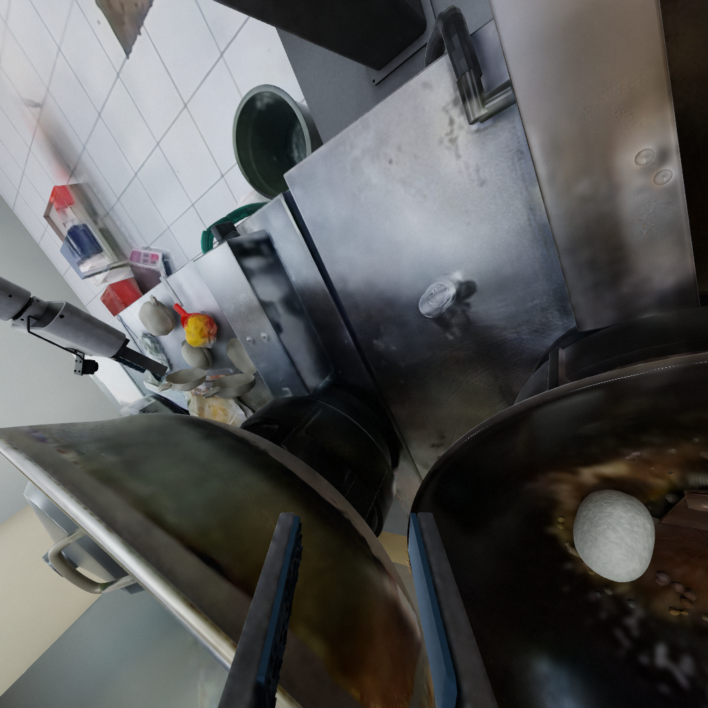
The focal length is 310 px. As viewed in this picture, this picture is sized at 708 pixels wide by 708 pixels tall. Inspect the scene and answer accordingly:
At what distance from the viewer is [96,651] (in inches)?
37.31

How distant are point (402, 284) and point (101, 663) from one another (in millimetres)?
1374

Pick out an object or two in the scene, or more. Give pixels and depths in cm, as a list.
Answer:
- small cup [435, 298]: 36.8 cm

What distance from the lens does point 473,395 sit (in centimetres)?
42.0

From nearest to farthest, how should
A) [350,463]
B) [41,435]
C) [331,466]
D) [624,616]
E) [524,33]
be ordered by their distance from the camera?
[524,33] < [41,435] < [624,616] < [350,463] < [331,466]

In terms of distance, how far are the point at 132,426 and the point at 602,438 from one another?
377 mm

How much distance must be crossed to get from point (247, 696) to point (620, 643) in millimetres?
360

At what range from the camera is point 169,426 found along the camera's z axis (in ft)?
0.94

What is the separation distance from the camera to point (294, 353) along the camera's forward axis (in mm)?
456

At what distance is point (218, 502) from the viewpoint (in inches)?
8.39

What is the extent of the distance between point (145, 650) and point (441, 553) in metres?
1.26

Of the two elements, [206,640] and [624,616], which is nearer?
[206,640]

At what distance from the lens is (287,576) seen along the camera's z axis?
0.10m

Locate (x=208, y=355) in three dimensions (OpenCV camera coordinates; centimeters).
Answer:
(-31.2, 0.2, 66.4)

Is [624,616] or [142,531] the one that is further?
[624,616]

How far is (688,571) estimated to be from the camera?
240 mm

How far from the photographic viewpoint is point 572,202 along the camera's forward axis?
0.724 feet

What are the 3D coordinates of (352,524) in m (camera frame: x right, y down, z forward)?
(-0.002, 0.154, 0.280)
